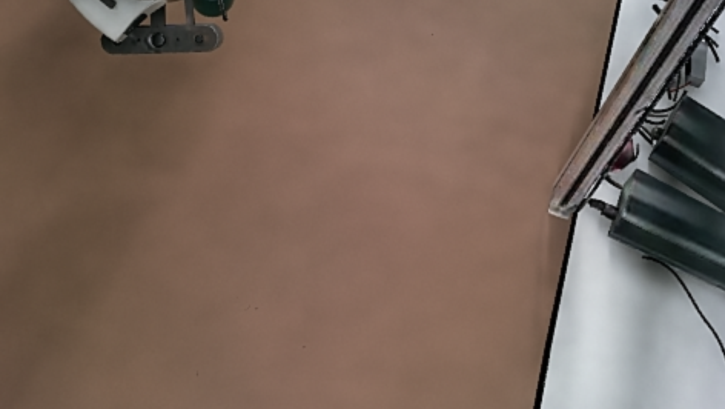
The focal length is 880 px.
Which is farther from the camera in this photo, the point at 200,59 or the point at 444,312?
the point at 200,59

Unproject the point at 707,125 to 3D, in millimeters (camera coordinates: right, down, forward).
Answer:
(539, -124, 1372)

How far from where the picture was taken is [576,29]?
1.513m

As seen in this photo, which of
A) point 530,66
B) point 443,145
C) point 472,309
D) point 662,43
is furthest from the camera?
point 530,66

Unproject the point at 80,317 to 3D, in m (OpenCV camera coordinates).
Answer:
(-0.355, 0.142, 1.108)

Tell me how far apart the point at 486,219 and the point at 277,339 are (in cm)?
35.9

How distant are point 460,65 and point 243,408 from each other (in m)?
0.663

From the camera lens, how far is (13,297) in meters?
1.107

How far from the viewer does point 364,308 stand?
1.178 meters

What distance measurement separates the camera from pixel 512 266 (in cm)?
124.8

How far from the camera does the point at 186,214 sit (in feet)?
3.960

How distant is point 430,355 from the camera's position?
3.798ft

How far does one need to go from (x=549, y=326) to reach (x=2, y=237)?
74.2cm

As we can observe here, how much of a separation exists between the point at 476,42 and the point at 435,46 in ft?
0.244

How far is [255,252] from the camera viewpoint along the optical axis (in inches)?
47.00

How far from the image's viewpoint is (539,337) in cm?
119.7

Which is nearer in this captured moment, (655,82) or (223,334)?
(655,82)
